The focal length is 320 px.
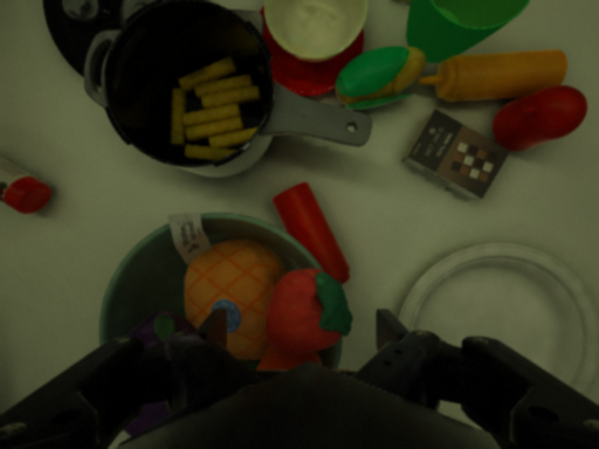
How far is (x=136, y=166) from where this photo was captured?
306 millimetres

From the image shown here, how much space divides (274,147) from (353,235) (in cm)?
11.1

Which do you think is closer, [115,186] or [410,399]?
[410,399]

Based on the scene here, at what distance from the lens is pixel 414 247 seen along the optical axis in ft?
0.992

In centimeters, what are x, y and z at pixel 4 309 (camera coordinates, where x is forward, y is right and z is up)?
(31.4, -28.7, -8.2)

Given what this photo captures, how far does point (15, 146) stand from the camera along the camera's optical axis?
30.8cm

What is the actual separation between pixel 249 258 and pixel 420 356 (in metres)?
0.151

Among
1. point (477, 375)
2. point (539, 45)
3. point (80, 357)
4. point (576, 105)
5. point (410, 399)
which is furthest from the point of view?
point (80, 357)

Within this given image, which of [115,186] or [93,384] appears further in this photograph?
[115,186]

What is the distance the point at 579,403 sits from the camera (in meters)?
0.077

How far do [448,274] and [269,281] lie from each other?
16.5cm

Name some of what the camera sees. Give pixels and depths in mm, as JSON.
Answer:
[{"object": "black saucepan", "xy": [145, 47], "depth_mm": 242}, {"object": "yellow bottle", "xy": [490, 78], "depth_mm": 261}, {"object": "toy fry", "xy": [221, 69], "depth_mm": 283}, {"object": "red toy", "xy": [548, 104], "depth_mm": 239}, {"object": "toy corn cob", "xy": [390, 71], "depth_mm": 255}]

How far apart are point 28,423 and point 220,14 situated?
0.802 feet

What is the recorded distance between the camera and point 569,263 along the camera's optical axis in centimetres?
30.0

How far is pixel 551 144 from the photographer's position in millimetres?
296

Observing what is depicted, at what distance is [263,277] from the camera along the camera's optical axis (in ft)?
0.738

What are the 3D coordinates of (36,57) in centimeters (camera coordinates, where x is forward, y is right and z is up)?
(30.4, -24.6, 15.6)

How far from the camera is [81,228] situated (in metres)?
0.309
